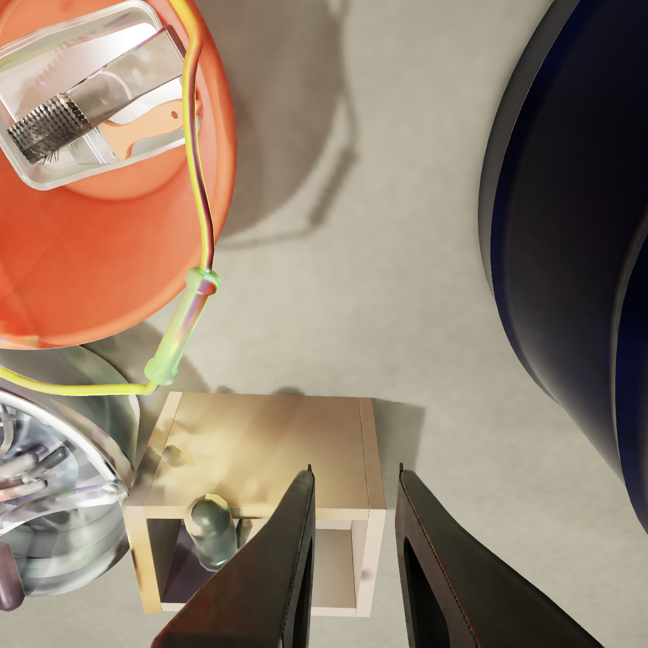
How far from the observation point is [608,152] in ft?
1.064

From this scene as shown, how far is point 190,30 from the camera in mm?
261

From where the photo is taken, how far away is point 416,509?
121 millimetres

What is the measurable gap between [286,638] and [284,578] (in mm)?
11

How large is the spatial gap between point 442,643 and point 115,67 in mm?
438

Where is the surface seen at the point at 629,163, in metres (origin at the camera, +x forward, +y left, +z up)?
(0.305, -0.176, 0.092)

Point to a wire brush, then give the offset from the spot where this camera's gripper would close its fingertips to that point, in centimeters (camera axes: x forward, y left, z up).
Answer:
[126,81], offset (26.3, 16.3, 23.6)

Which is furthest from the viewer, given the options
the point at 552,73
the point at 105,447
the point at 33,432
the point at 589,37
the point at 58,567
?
the point at 58,567

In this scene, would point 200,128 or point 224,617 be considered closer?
point 224,617

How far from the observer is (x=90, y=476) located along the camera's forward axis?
600 mm

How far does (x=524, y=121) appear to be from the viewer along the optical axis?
1.392 ft

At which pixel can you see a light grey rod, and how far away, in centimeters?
[30, 457], 55.6 centimeters

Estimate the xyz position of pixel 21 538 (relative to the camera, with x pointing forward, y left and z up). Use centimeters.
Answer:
(64.0, 36.6, -26.0)

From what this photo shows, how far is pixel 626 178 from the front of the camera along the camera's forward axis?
305 millimetres

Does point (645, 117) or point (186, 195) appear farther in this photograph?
point (186, 195)

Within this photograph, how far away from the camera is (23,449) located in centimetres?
57.6

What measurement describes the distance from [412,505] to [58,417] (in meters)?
0.442

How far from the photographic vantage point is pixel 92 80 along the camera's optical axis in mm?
425

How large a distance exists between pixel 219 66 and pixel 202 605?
0.290 meters

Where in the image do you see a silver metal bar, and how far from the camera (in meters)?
(7, 524), 0.589 meters

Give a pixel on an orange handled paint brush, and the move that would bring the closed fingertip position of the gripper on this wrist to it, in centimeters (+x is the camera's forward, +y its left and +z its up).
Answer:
(90,150), offset (34.0, 22.5, 20.7)
